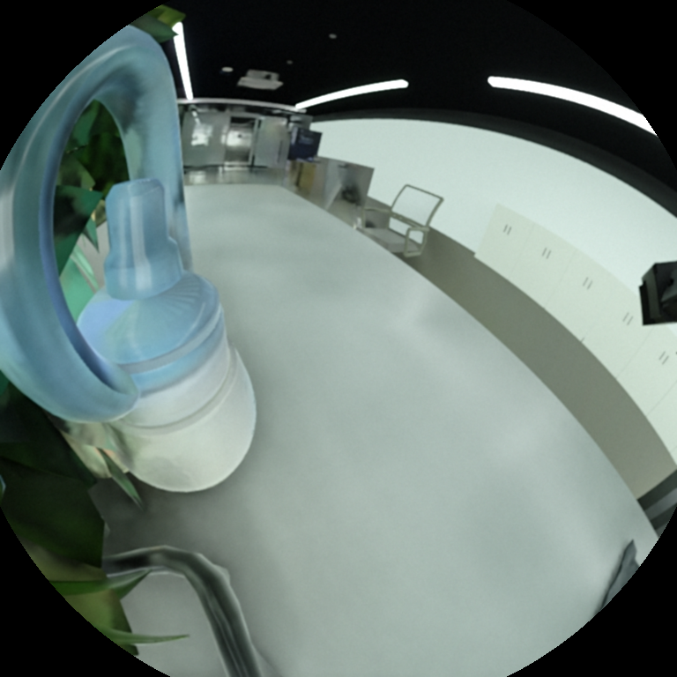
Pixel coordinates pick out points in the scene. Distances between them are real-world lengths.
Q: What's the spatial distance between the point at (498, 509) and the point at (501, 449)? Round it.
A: ~6 centimeters
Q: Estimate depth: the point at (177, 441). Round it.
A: ~8 centimeters
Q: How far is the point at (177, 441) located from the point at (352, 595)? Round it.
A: ~13 centimeters
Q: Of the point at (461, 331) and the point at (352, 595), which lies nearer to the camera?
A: the point at (352, 595)
